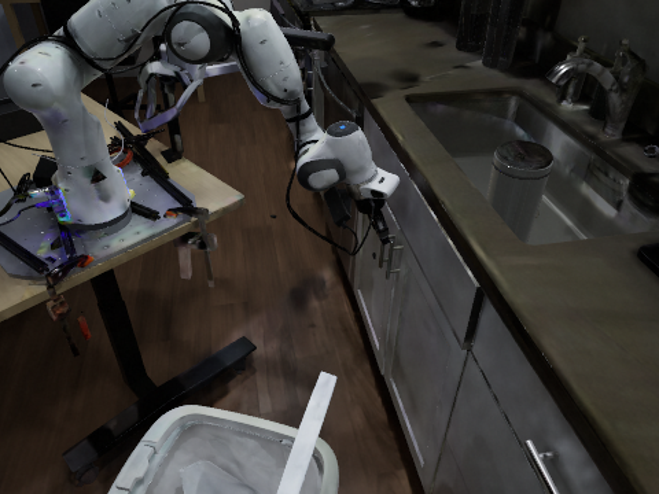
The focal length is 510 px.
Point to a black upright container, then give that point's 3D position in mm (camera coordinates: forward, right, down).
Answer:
[512, 15], at (1548, 556, -700)

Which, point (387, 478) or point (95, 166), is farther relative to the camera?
point (387, 478)

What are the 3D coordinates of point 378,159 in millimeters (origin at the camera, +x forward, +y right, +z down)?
(1442, 138, -246)

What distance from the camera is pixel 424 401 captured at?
4.261ft

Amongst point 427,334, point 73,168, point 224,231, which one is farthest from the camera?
point 224,231

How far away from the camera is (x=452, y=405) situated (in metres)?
1.093

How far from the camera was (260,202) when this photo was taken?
272.7 centimetres

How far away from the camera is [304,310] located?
2079 mm

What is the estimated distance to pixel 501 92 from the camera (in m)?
1.515

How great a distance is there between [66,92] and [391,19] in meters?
1.550

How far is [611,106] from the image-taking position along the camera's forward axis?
47.93 inches

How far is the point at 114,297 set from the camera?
147.9 centimetres

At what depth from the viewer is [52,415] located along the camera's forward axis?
66.32 inches

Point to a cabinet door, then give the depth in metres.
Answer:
(426, 383), 1.273 metres

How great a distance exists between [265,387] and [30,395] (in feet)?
2.617

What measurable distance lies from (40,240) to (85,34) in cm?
51.0

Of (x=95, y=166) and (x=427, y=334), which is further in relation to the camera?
(x=427, y=334)

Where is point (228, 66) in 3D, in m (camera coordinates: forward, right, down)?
(1.524, -0.300, -0.538)

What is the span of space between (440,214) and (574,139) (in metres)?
0.540
